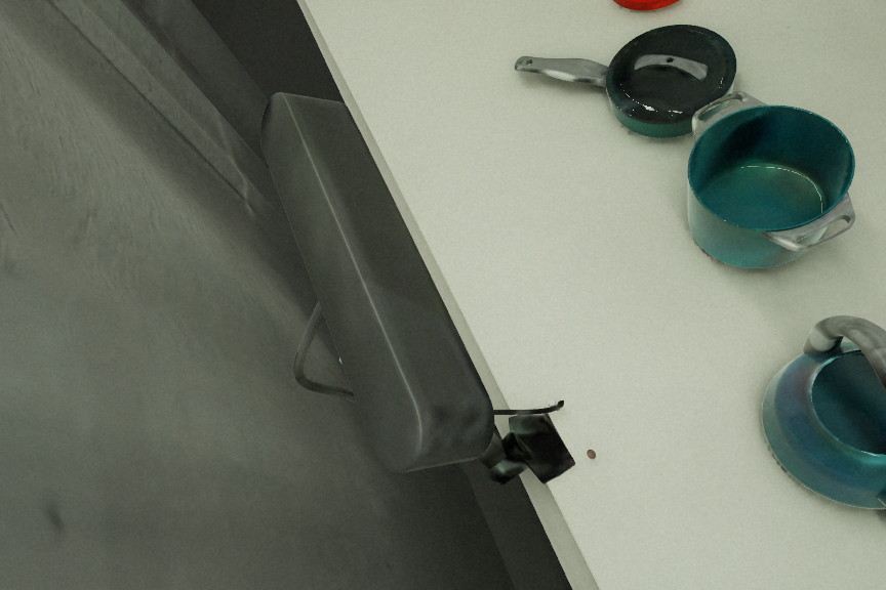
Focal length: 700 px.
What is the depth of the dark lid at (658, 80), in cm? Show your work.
Real size ≈ 11.5 cm
Edge pixels: (617, 109), (722, 37)
Size in pixels = √((722 − 617)² + (109 − 37)²) = 127 px
Depth = focal length × real size ÷ size in pixels = 700 × 11.5 ÷ 127 = 63.4 cm
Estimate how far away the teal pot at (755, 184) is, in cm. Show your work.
Real size ≈ 13.0 cm
Edge pixels: (771, 105), (771, 267)
Size in pixels = 267 − 105 = 162 px
Depth = focal length × real size ÷ size in pixels = 700 × 13.0 ÷ 162 = 56.2 cm
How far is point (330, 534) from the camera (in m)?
0.596
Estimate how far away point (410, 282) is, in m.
0.246
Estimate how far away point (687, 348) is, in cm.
58.8
